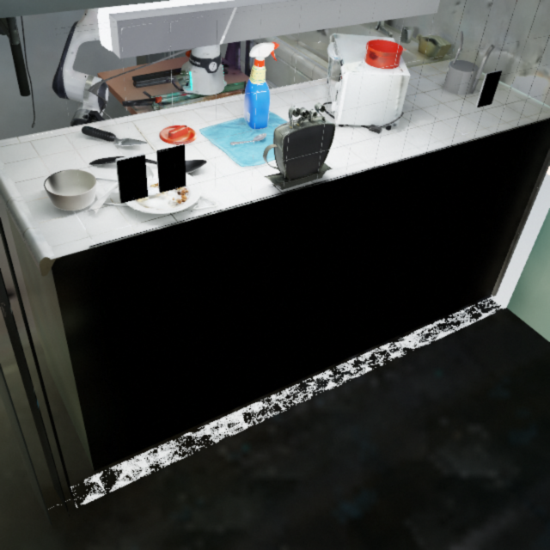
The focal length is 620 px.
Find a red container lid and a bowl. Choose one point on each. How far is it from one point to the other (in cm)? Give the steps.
Red container lid: at (191, 136), depth ≈ 198.3 cm
Bowl: at (59, 186), depth ≈ 167.5 cm
Offset in the image plane ≈ 37.6 cm
Depth offset = 198.3 - 167.5 = 30.8 cm
Total distance = sqrt(offset in the image plane^2 + depth offset^2) = sqrt(37.6^2 + 30.8^2) = 48.6 cm
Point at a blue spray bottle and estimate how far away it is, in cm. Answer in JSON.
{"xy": [250, 114], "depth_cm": 202.6}
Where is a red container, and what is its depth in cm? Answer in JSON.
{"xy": [388, 53], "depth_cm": 198.4}
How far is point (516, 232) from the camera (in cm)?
270.4
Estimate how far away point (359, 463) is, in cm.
218.0
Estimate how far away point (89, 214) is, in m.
1.625
